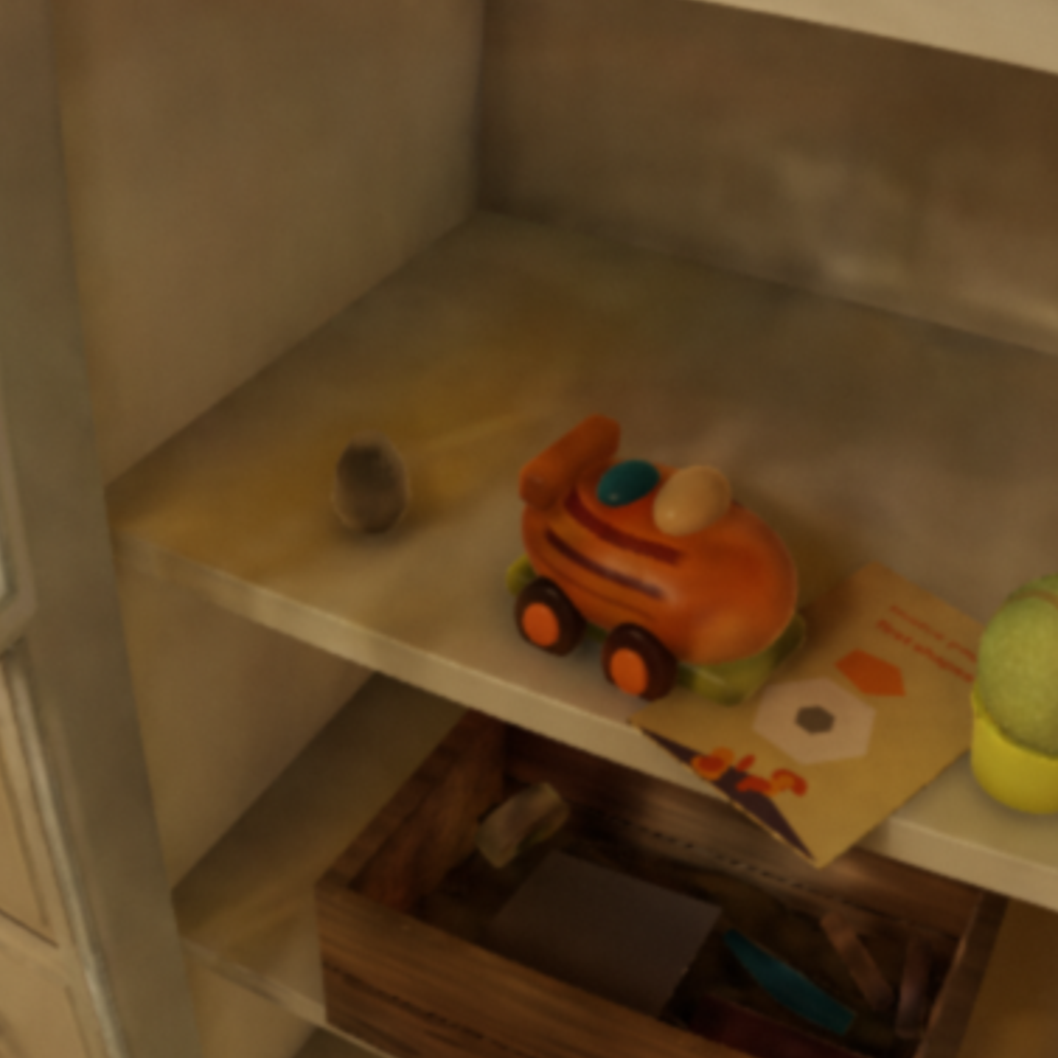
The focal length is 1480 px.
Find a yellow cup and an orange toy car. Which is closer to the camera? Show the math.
Yellow cup: pixel (1006, 770), depth ≈ 47.8 cm
Orange toy car: pixel (621, 545), depth ≈ 54.2 cm
Depths: 47.8 < 54.2
Answer: yellow cup
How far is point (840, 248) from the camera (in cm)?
82.0
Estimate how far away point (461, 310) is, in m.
0.808
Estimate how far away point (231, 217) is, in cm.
69.0
